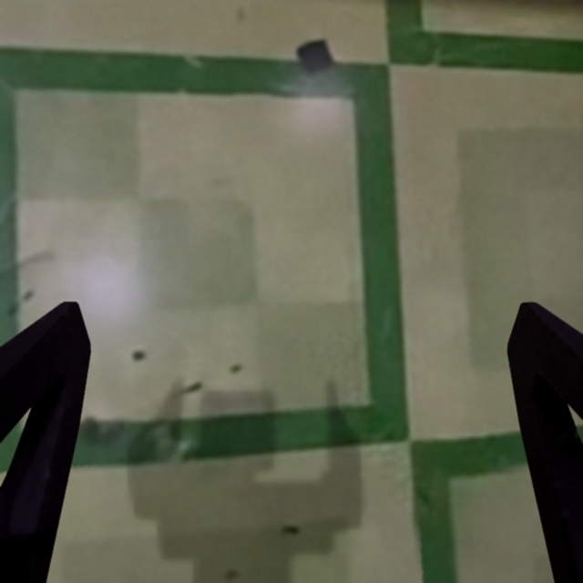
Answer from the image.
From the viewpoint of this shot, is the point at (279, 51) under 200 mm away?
no
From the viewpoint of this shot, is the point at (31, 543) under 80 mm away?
no
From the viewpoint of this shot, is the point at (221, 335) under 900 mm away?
yes
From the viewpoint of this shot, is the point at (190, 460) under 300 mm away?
no
